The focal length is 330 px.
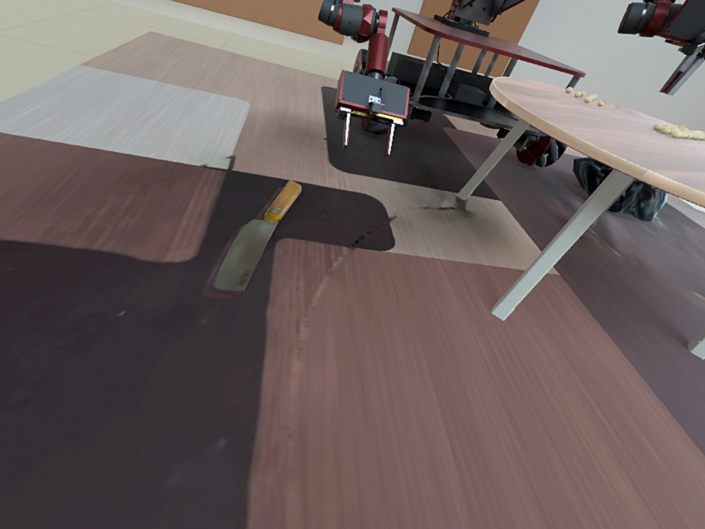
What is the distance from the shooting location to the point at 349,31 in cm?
74.2

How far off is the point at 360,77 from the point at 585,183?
3.185 ft

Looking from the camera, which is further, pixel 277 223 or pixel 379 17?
pixel 379 17

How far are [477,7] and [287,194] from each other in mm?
1078

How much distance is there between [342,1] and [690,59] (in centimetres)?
85.4

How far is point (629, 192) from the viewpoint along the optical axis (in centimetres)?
110.8

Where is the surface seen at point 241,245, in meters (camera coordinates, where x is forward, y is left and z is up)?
(0.557, 0.196, 0.035)

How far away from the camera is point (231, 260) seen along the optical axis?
52.3 cm

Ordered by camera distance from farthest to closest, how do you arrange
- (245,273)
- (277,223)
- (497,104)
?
1. (497,104)
2. (277,223)
3. (245,273)

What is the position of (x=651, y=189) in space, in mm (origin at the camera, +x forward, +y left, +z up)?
(1070, -929, 237)

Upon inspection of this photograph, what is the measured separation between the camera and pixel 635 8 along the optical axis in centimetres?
85.6

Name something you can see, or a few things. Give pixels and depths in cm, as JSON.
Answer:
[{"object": "knife", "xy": [249, 234], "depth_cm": 58.2}]

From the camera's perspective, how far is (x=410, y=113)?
1.075 metres

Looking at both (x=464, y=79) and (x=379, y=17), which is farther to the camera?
(x=464, y=79)

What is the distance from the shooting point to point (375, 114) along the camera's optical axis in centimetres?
70.4

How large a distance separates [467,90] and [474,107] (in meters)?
0.061

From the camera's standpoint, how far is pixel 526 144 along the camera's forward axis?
4.026 feet

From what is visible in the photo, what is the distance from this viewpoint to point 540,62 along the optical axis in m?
0.957
